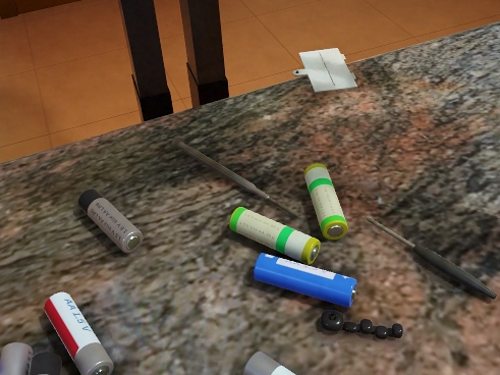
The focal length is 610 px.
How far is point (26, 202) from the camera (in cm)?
37.6
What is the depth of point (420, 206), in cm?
34.3
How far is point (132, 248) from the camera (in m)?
0.33
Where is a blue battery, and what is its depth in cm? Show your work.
Position in the image: (336, 284)
Endpoints: (255, 264), (355, 294)
Apparent size = sqrt((355 - 255)**2 + (294 - 264)**2) = 104 px
Actual size ~ 5.0 cm
Depth = focal length * actual size / apparent size = 610 * 5.0 / 104 = 29.3 cm
